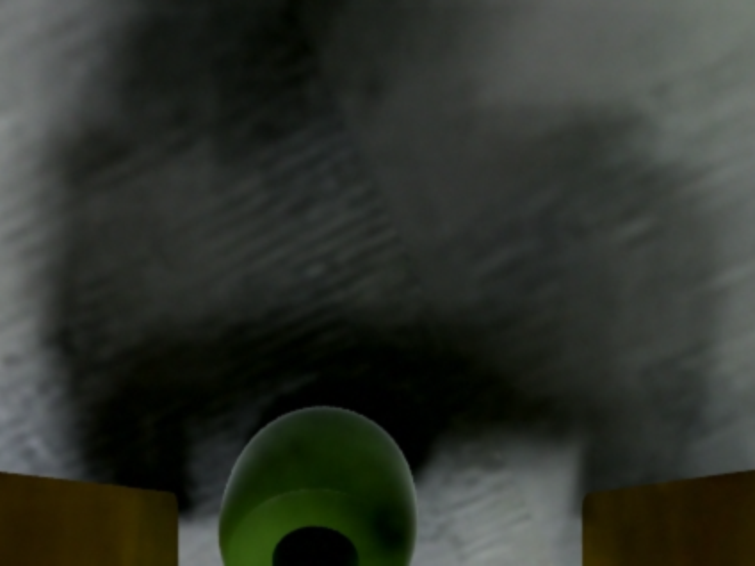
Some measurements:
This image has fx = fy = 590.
1. If the jaws kept going straight ahead, would they pass within 3.9 centimeters of the spot at pixel column 723, row 431? Yes or no?
No
2. Compute the up-down displacement of the spot at pixel column 618, row 433 from the gripper's pointing axis in the end effector's frame. I need it in centimeters.
1.3 centimeters up
3. Which way is the spot at pixel column 36, row 456 from the fingertips, left or right, and how far in centimeters?
5.6 centimeters to the left
4. What's the depth of the spot at pixel column 723, row 431 in this frame in centimeters?
9.6 centimeters
